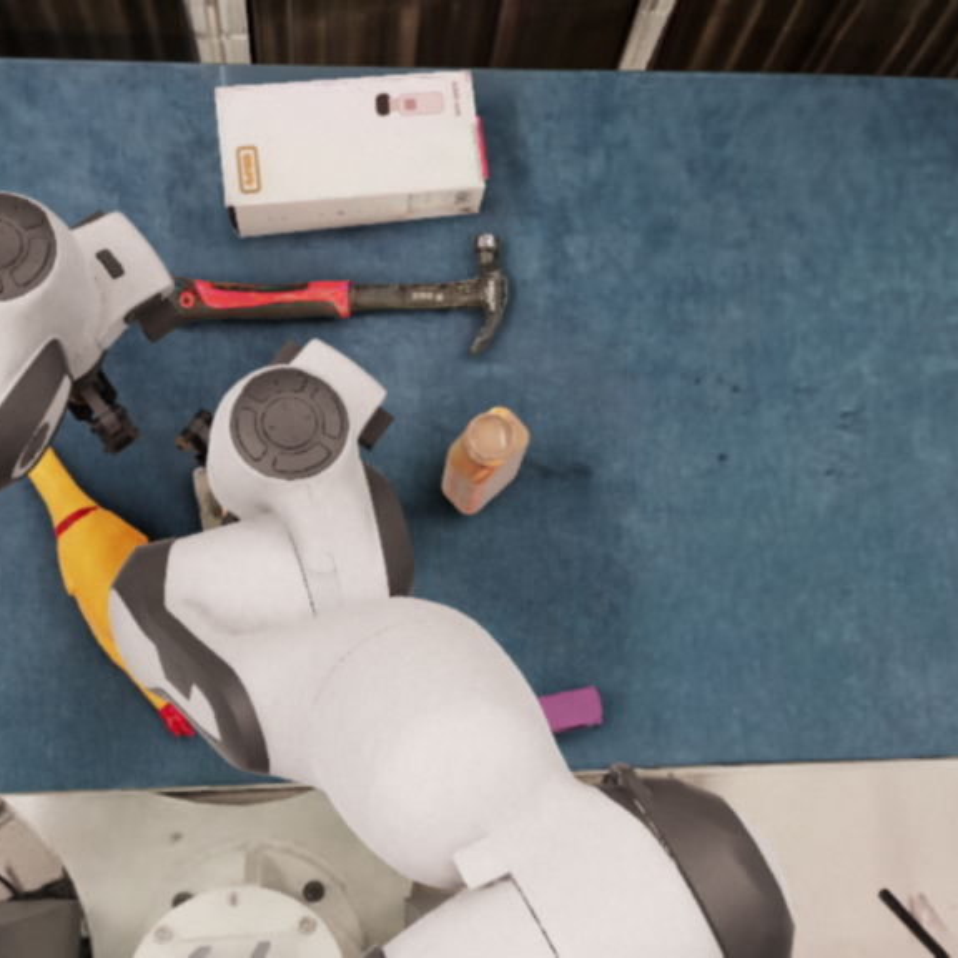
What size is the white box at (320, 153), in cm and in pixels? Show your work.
Real size ~ 21.0 cm
Edge pixels: (221, 163), (483, 137)
Size in pixels = sqrt((483 - 221)**2 + (163 - 137)**2) = 263 px
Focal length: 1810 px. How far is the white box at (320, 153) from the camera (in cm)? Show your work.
Depth = focal length * real size / size in pixels = 1810 * 21.0 / 263 = 144.5 cm
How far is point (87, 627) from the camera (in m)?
1.432
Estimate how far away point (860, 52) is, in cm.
177.3
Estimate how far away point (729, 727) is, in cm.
150.7
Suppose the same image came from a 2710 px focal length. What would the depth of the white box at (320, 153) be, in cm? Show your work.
Depth = focal length * real size / size in pixels = 2710 * 21.0 / 263 = 216.4 cm
